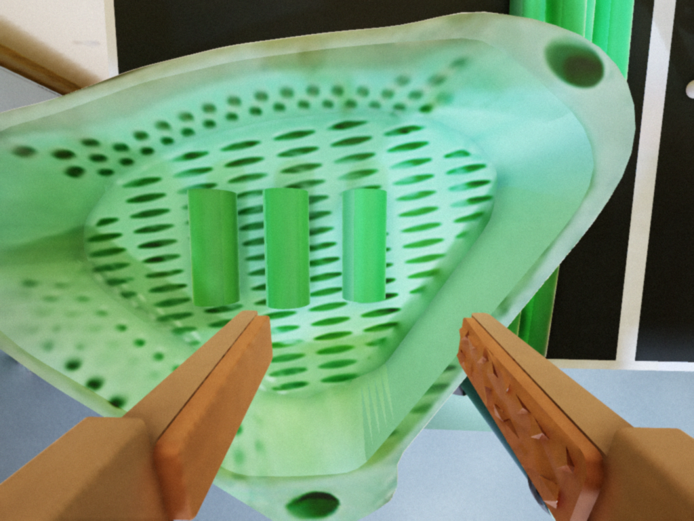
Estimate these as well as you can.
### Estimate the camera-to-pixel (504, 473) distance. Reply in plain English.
It's roughly 112.7 cm from the lens.

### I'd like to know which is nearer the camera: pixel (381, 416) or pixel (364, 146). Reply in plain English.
It's pixel (381, 416).

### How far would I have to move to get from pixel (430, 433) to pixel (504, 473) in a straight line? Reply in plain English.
Roughly 36.7 cm in a straight line.

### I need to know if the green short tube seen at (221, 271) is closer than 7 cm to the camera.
no

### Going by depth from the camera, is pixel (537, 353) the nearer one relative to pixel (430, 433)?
yes

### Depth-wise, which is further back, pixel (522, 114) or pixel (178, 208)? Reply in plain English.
Pixel (178, 208).

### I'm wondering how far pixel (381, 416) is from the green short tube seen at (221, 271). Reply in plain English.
The distance is about 13.8 cm.

